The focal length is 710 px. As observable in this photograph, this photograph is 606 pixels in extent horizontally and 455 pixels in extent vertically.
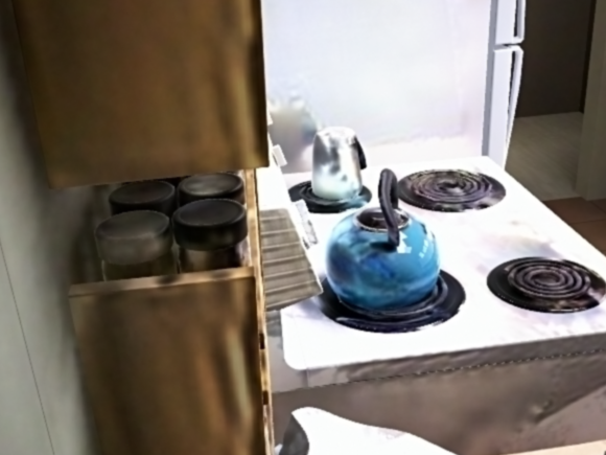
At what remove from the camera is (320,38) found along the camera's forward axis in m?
1.762

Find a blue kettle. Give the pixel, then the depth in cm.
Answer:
(351, 255), 107.1 cm

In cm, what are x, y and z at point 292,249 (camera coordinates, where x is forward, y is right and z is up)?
(90.1, -1.4, -2.8)

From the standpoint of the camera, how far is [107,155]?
0.325 m

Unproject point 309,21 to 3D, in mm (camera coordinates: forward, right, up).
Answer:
(1741, 17, 506)

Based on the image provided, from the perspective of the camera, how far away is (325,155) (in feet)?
4.791

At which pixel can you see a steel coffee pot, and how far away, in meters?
(347, 161), 1.464 meters

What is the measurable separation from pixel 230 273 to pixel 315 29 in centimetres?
148.1

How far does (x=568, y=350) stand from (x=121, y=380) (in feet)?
2.688

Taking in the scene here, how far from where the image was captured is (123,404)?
379 millimetres

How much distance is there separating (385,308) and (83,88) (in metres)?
0.826

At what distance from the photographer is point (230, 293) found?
1.184ft

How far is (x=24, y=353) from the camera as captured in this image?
0.269 meters

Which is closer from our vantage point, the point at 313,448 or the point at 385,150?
the point at 313,448

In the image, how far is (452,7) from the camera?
178.1 centimetres

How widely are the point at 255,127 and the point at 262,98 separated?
14 mm

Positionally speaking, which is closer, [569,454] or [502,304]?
[569,454]

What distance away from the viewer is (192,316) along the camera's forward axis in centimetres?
36.3

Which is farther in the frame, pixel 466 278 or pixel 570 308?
pixel 466 278
